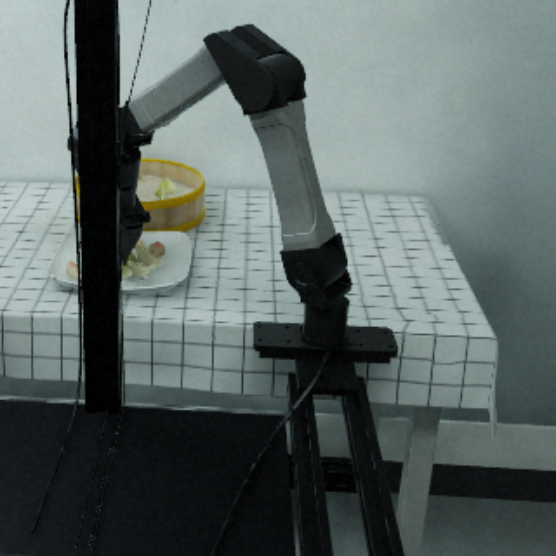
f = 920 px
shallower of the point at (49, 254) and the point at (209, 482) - the point at (209, 482)
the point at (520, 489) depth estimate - 7.5 feet
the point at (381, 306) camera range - 4.9 feet
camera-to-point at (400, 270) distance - 5.3 feet
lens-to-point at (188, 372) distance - 4.7 feet
